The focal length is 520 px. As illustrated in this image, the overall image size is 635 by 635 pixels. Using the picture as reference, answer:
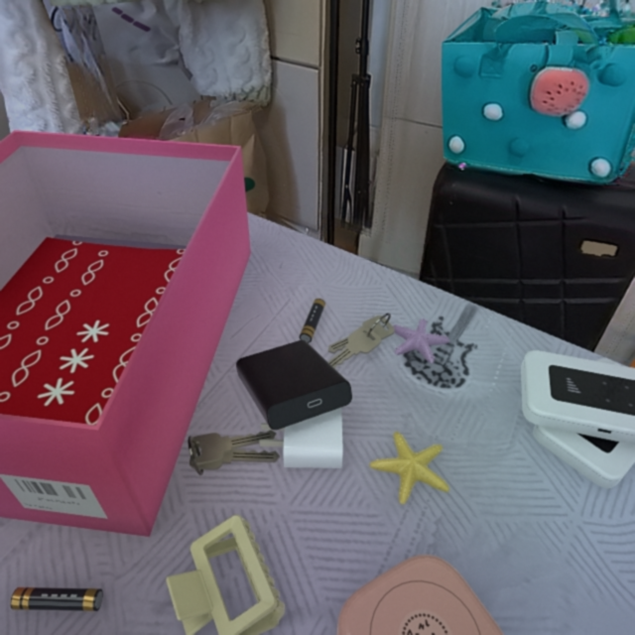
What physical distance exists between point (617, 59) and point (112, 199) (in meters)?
0.669

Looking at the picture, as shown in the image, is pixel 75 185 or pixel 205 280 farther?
pixel 75 185

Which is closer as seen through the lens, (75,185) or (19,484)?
(19,484)

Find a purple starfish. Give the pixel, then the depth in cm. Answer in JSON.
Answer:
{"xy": [419, 337], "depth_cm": 40.9}

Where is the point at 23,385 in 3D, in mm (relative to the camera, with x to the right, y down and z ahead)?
(-208, 48, 370)

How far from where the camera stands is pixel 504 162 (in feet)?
2.799

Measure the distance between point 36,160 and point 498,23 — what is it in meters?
0.603

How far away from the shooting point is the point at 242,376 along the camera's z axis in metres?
0.364

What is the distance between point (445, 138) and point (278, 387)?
0.681 meters

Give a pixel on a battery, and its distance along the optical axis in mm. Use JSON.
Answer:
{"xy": [80, 598], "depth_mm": 269}

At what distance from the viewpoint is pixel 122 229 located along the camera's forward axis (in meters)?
0.495

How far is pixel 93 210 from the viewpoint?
0.484m

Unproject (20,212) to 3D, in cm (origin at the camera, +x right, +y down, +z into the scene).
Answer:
(-25.7, -9.1, 45.3)

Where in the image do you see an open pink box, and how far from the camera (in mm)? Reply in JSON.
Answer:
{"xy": [197, 200], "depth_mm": 462}

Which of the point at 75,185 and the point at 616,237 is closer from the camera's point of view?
the point at 75,185

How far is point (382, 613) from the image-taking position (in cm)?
25.3

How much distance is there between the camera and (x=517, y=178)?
2.770 ft

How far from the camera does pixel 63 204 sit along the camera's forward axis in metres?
0.483

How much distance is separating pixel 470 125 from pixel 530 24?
187mm

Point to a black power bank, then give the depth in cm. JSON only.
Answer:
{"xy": [282, 401], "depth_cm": 31.5}

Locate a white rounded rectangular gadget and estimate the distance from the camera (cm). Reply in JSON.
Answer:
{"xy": [575, 450], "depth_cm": 33.1}

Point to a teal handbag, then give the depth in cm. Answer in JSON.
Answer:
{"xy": [508, 111], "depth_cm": 79.3}

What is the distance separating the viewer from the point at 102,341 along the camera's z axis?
40.1 cm
